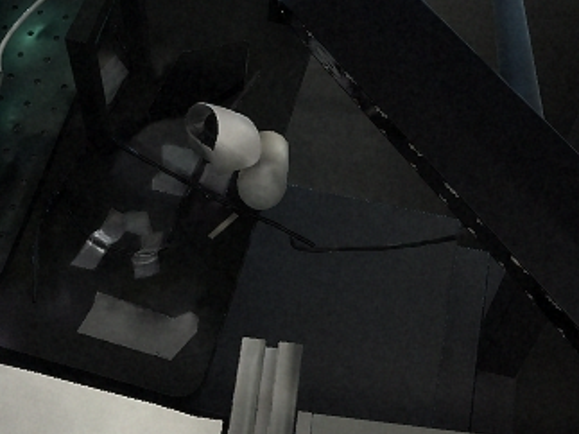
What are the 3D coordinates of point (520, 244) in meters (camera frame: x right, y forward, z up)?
(0.060, 0.285, -0.007)

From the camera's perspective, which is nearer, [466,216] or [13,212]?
[466,216]

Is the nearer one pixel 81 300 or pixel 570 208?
pixel 570 208

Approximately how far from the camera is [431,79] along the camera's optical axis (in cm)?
30.8

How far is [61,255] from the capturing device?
33.19 inches

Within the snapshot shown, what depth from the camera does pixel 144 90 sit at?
0.928 metres

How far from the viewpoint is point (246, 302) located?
1.490 meters

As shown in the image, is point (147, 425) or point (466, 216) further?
point (147, 425)

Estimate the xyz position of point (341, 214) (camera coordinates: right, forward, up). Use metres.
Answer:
(0.076, 1.571, 0.005)

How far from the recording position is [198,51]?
93.5cm

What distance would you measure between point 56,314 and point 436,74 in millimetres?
568

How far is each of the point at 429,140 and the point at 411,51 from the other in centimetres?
3.0

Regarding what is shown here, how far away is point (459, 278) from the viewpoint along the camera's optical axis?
165.2 cm

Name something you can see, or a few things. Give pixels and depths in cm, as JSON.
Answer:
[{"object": "white rounded gadget", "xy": [267, 182], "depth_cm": 84.1}]

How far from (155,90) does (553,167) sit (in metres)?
0.672

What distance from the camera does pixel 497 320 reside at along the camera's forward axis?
1.466m

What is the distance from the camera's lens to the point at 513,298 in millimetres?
1377

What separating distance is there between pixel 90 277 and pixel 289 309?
67.7 cm
